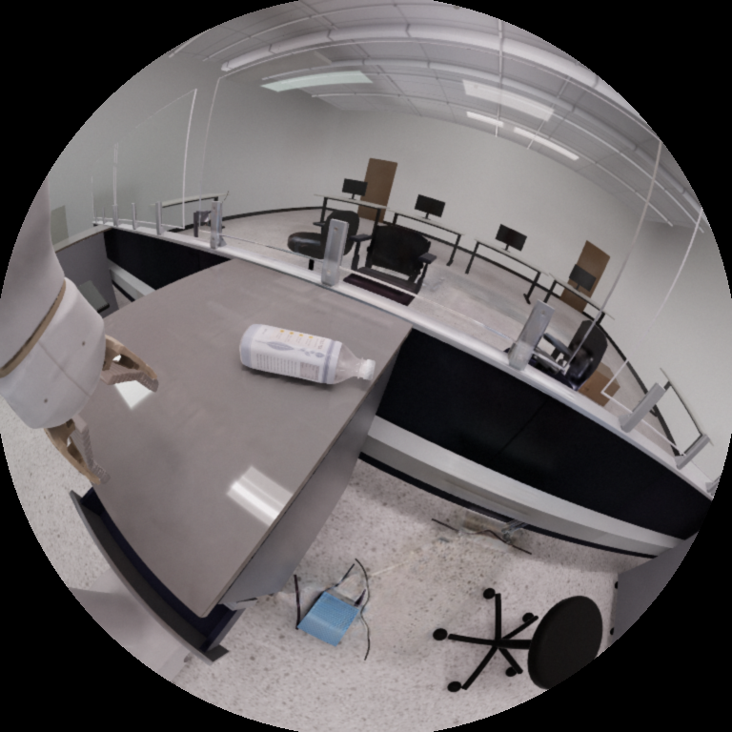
In this photo, of point column 216, row 459 and the stool at column 487, row 593, the more distant one is the stool at column 487, row 593.
In this photo, of the plastic bottle at column 264, row 354 and point column 86, row 294, the one closer to the camera is the plastic bottle at column 264, row 354.
Point column 333, row 379 sits 14.4 inches from the camera.
In the real scene, the blue square at column 324, row 612 and the plastic bottle at column 264, row 354 are separated by 36.5 inches, point to point.
The blue square at column 324, row 612 appears at a camera distance of 23.6 inches.
Along the camera's viewing axis, point column 133, row 243 is 41.5 inches out.
Point column 230, row 316 and the stool at column 487, row 593 are 54.0 inches apart.
In this photo, of point column 230, row 316 and point column 551, row 419, the more distant one is point column 551, row 419.
